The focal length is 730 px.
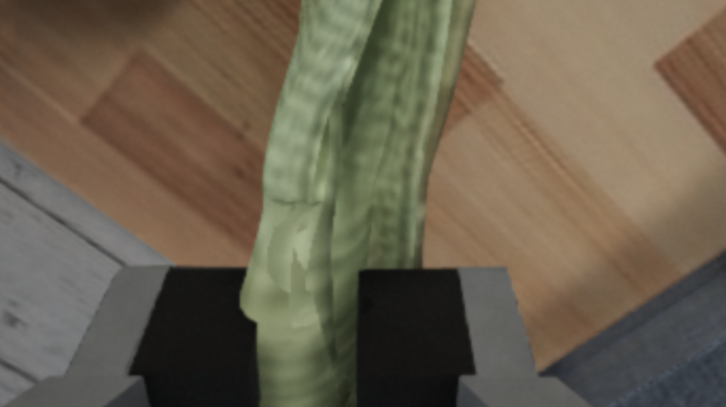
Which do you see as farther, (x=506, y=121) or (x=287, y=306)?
(x=506, y=121)

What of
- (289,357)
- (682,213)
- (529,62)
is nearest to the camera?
(289,357)

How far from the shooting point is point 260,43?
0.623 ft

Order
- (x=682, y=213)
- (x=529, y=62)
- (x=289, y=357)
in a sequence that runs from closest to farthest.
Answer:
(x=289, y=357), (x=529, y=62), (x=682, y=213)

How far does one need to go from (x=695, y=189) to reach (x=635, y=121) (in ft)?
0.10

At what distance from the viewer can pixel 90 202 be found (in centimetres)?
21.4

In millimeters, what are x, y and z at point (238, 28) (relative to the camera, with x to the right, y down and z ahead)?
(-32, -44, 188)

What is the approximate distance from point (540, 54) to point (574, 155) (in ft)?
0.11

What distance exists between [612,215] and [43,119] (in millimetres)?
163

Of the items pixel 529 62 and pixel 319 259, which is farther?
pixel 529 62

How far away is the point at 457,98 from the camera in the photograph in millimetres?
197

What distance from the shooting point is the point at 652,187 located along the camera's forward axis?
0.689ft

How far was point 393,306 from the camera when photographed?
6.4 centimetres

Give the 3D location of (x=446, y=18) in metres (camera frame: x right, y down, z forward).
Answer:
(0.007, -0.017, 0.066)

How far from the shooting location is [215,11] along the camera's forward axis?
18.6 centimetres

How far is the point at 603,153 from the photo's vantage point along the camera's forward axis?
0.20 metres

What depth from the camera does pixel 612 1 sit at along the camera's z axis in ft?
0.60

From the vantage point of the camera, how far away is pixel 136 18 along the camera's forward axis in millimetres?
187

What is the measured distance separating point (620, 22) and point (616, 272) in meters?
0.08

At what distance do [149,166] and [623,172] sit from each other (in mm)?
134

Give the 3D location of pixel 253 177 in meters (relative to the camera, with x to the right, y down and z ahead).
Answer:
(-0.031, -0.008, 0.209)

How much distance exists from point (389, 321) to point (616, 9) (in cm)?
14.8

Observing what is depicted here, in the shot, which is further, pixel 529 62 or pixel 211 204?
pixel 211 204
